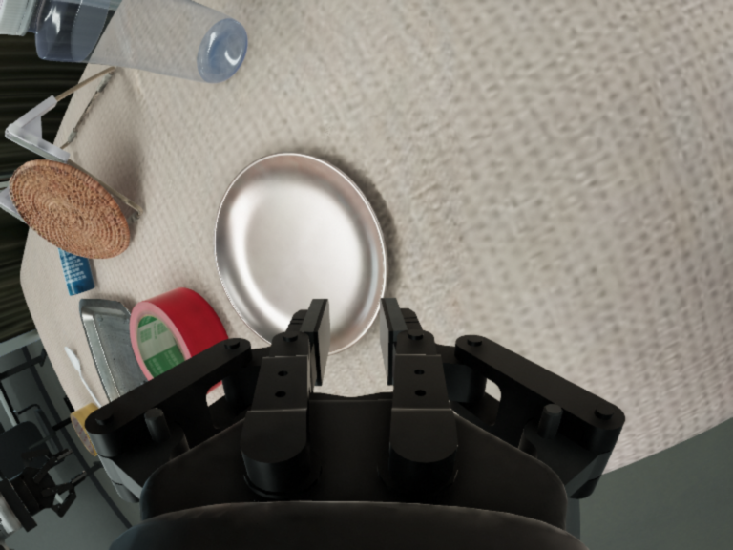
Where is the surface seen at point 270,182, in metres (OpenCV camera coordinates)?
(-0.065, -0.062, 0.237)

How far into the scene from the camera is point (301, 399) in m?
0.07

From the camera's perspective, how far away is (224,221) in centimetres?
25.4

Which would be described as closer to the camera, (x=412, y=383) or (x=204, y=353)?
(x=412, y=383)

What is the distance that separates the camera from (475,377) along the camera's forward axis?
4.22 inches

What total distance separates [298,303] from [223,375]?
0.516 feet

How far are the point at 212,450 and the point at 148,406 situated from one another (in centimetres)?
2.4

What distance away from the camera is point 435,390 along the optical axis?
78 mm

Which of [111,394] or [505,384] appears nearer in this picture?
[505,384]

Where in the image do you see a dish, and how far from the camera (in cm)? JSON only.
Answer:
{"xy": [310, 247], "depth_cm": 23.9}

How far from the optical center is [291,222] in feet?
0.79

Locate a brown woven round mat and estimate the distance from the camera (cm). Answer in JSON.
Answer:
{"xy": [73, 203], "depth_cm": 27.0}

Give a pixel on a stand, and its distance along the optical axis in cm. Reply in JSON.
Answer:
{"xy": [31, 127], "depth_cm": 20.4}

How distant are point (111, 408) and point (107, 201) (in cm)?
28.4

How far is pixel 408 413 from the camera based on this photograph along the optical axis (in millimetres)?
66

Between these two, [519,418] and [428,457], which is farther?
[519,418]

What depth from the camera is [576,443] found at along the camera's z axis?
0.230 ft

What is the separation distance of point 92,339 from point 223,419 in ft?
1.58

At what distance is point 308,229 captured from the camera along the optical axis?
0.24 m

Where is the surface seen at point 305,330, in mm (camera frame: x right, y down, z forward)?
(-21, 19, 123)
